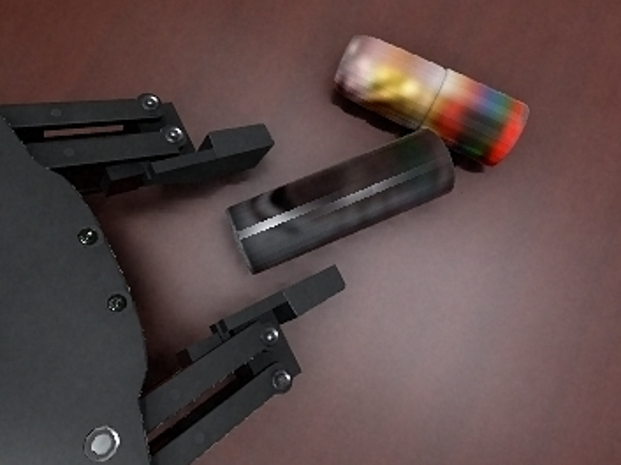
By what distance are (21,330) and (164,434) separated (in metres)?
0.042

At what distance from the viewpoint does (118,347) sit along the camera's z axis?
8.8 cm

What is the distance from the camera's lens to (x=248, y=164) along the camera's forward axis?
138mm

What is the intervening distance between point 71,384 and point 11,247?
2.8cm

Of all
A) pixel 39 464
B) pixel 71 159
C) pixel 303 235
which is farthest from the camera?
pixel 303 235

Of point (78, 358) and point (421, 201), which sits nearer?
point (78, 358)

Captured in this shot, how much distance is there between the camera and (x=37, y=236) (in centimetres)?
8.8

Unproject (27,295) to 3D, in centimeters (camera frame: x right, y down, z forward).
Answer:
(-5.2, 1.1, 8.3)

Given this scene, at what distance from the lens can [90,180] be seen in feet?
0.364

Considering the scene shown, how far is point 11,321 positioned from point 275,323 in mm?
58

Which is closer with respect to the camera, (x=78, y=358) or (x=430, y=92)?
(x=78, y=358)

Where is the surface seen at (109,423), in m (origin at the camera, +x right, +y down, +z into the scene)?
(-0.036, 0.035, 0.083)

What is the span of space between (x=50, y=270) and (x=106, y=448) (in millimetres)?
34

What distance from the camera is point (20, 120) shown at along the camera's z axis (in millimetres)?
98

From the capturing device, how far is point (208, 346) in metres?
0.106

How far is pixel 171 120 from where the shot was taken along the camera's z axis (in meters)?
0.121

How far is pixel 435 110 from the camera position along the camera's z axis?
0.459 feet
